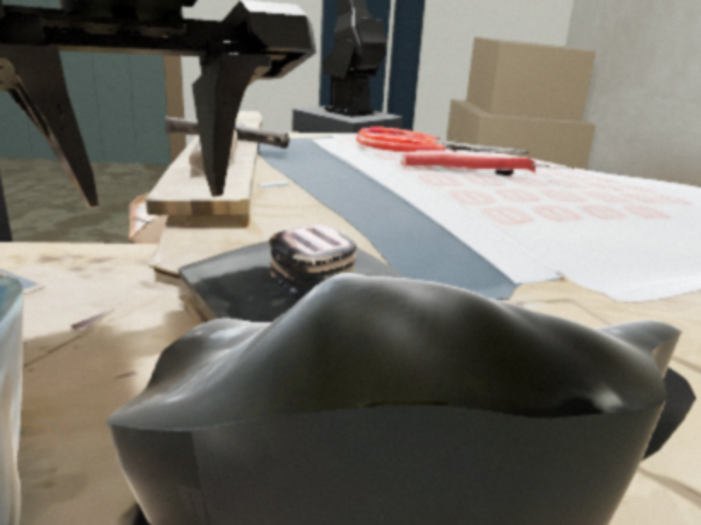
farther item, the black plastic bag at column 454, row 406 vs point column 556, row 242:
point column 556, row 242
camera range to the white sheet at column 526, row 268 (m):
0.420
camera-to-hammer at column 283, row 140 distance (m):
0.697
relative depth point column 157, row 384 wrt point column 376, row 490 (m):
0.073
